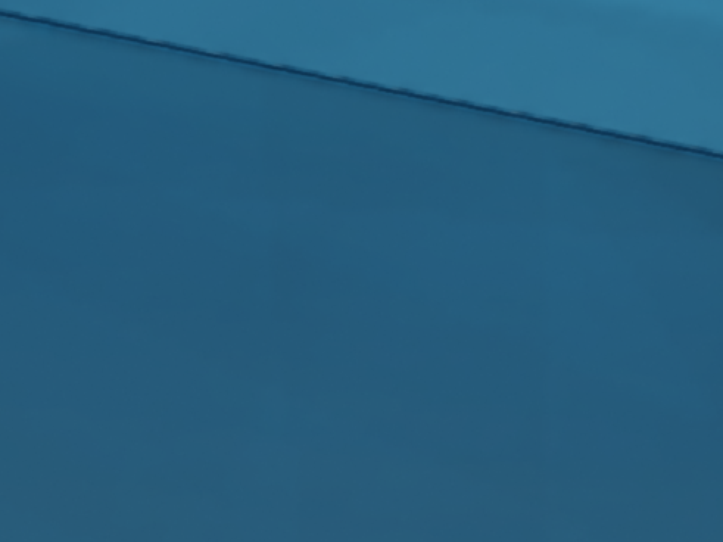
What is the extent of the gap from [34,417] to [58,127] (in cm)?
2.0

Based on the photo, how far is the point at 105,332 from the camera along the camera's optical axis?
39.8 cm

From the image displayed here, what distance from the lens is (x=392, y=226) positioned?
38.2 cm

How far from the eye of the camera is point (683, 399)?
371 millimetres

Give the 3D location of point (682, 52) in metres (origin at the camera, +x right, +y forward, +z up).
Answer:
(0.019, 0.366, 0.013)

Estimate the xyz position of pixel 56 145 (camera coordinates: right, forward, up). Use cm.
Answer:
(-1.9, 39.7, 0.8)

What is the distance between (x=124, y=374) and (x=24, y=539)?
0.015 meters

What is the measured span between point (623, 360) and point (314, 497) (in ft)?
0.088

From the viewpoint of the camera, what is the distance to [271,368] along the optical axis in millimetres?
390

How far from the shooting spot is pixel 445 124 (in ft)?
1.239

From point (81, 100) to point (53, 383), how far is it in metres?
0.019

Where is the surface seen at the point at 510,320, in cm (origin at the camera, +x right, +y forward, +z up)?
(0.9, 37.8, -0.3)

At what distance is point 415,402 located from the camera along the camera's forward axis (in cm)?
38.4

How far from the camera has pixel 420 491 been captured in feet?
1.264

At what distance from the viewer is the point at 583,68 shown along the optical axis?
1.216 feet

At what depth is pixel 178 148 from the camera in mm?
391
